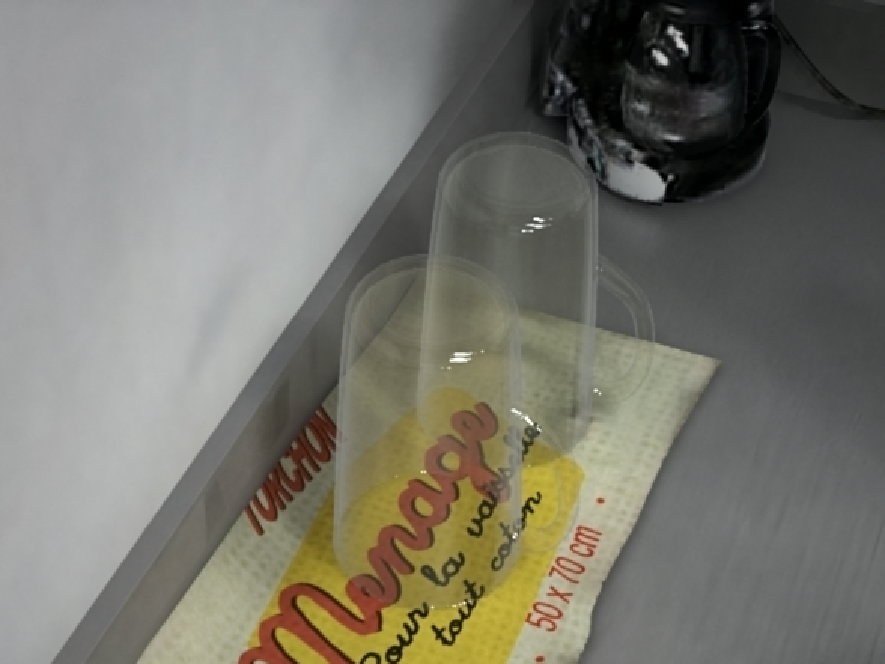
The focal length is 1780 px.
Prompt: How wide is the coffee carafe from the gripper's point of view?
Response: About 0.13 meters

